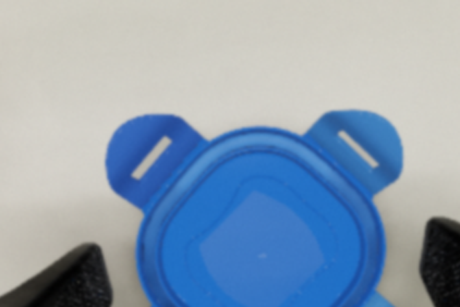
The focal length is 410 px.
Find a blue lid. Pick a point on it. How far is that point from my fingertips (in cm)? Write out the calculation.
Where the fingertips would meet: at (266, 259), depth: about 12.0 cm
Blue lid: at (300, 243), depth: about 14.2 cm
Ahead = object depth - fingertip depth = 14.2 - 12.0 = 2.2 cm
Right of the fingertips: about 1.2 cm
Down from the fingertips: about -0.2 cm
Straight-line distance = sqrt(ahead^2 + right^2 + down^2) = sqrt(2.2^2 + 1.2^2 + (-0.2)^2) = 2.5 cm
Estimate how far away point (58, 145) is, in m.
0.139
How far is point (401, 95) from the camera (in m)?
0.147
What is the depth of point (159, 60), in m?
0.141
